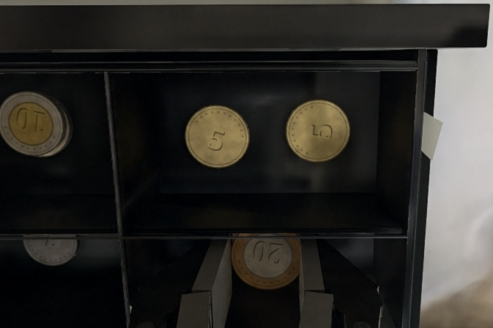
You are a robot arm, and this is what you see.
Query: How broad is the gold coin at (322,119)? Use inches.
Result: 1.1 inches
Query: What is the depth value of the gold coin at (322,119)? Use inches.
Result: 5.8 inches
